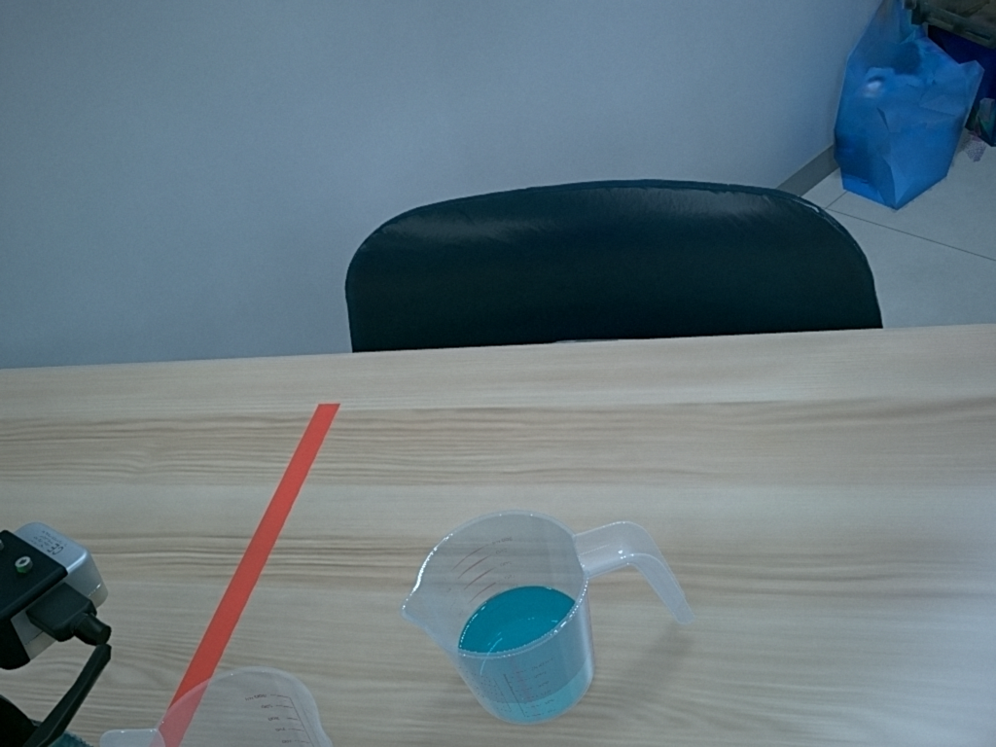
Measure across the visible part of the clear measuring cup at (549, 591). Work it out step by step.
True size: about 12.4 cm
Edge pixels: (451, 662), (641, 526)
Apparent size = sqrt((641 - 451)^2 + (662 - 526)^2) = 234 px
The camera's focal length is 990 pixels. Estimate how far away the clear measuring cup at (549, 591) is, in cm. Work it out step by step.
Distance = focal length * true size / apparent size = 990 * 12.4 / 234 = 52.5 cm
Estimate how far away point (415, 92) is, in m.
1.455
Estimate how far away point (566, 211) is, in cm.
83.8
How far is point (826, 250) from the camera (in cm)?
74.4
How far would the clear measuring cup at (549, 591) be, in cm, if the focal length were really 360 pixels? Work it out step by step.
Distance = focal length * true size / apparent size = 360 * 12.4 / 234 = 19.1 cm
